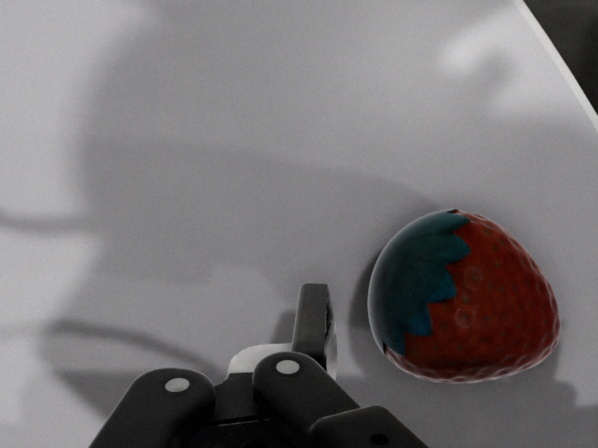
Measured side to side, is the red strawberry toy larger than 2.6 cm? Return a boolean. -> true
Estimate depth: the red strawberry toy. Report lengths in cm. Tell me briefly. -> Roughly 15.3 cm from the viewpoint.
